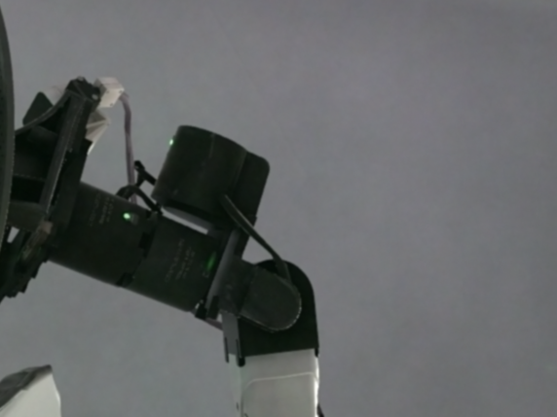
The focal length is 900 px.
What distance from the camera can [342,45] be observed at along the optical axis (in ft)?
3.43

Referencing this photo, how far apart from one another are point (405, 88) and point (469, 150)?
0.11m

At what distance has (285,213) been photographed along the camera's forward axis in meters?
1.01

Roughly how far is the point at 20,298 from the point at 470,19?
611mm

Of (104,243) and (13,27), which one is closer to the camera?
(104,243)

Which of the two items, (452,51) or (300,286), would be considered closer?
(300,286)

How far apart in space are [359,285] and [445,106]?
0.24m

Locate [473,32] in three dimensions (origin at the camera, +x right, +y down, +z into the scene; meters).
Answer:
(0.237, -0.214, 1.089)

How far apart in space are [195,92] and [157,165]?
0.09 metres

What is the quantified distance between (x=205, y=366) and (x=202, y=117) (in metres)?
0.27

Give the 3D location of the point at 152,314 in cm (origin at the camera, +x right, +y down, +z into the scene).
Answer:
(-13.3, 11.3, 95.8)

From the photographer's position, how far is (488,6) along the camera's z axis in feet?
3.60

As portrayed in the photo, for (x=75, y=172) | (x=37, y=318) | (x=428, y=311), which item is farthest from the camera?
(x=428, y=311)

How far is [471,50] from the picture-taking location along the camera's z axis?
1.09 meters

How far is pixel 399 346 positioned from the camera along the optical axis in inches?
40.09

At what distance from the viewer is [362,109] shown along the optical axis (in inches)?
41.06

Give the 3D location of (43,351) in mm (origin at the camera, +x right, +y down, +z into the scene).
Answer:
(-239, 146, 928)

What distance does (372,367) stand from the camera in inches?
39.66

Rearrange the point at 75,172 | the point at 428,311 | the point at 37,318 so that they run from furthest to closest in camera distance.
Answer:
the point at 428,311
the point at 37,318
the point at 75,172

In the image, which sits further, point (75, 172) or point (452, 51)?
point (452, 51)

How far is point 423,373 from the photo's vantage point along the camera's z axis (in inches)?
40.20

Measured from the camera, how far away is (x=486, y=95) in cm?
108.3

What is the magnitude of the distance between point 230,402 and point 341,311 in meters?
0.16
